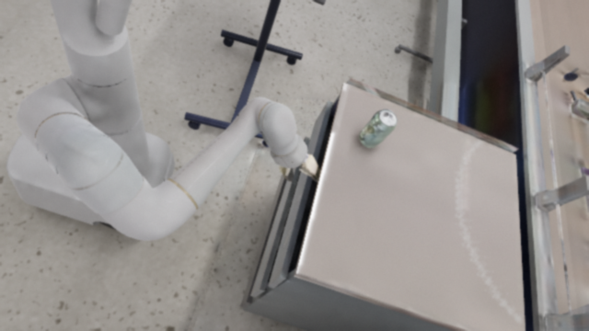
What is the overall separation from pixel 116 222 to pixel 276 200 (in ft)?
3.176

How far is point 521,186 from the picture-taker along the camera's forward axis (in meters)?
1.362

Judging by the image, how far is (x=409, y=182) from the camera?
43.43 inches

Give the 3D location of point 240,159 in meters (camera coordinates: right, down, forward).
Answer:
(-0.271, -0.030, 1.937)

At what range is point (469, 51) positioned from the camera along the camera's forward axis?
2.173 meters

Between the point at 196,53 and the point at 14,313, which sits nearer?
the point at 14,313

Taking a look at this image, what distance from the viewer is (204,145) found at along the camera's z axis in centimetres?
191.3

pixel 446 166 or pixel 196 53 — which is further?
pixel 196 53

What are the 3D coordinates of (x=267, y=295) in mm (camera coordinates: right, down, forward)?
(-85, 409, 1209)

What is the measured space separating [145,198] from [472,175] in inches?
37.51

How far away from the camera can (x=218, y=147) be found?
2.788 feet

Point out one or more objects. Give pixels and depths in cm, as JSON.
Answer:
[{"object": "can", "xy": [376, 134], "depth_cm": 104.3}]

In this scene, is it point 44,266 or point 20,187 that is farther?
point 44,266

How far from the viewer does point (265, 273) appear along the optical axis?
1.214m

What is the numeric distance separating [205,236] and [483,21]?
1874 mm

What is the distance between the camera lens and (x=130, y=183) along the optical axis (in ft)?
2.204

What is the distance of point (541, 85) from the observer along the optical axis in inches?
67.88

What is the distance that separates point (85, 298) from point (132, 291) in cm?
17.0
